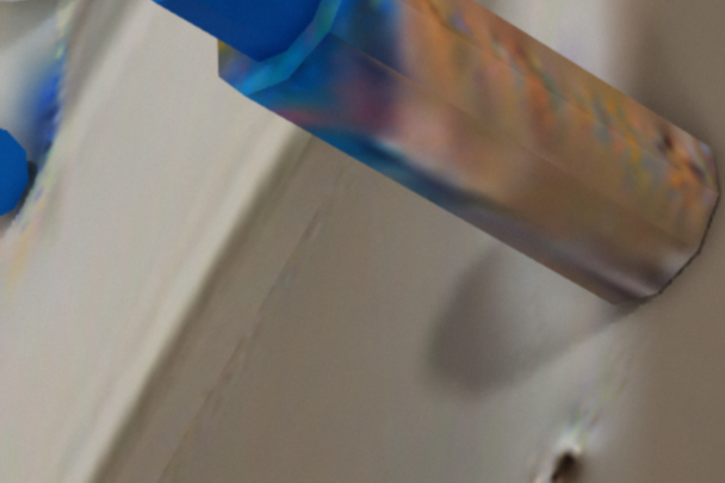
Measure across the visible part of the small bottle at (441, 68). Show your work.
Physical size ≈ 3.2 cm
Opposite edges: (382, 174), (478, 3)
Size in the image = √((478 − 382)² + (174 − 3)²) = 196 px
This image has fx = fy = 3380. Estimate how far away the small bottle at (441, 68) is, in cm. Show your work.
Distance from the camera = focal length × physical size ÷ size in the image = 3380 × 3.2 ÷ 196 = 55.2 cm
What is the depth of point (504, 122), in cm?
55.4
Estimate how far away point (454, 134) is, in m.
0.551
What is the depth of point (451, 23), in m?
0.547
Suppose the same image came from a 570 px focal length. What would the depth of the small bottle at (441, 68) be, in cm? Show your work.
Distance from the camera = focal length × physical size ÷ size in the image = 570 × 3.2 ÷ 196 = 9.3 cm
